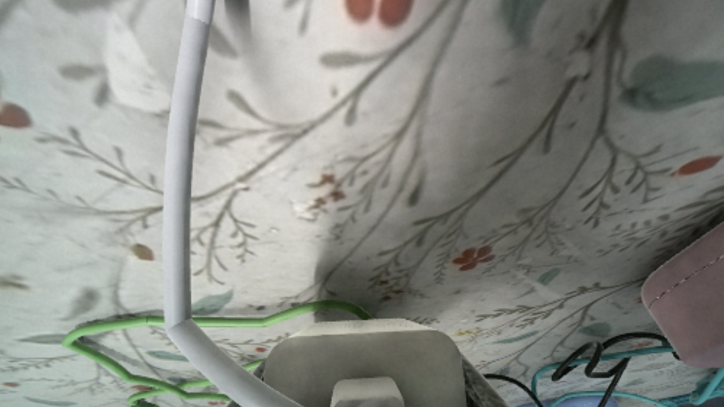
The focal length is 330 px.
How far does the camera sit from the spot at <303, 170>? In inches, please.
Answer:
3.0 inches
Say the depth of the black usb cable at <555, 377>. In inches, please.
Answer:
8.1 inches
Estimate depth: the white cable at <180, 139>. In inches, please.
Answer:
1.7 inches
Compare the spot at <507, 180> with the spot at <513, 258>: which one is closer to the camera?
Answer:
the spot at <507, 180>
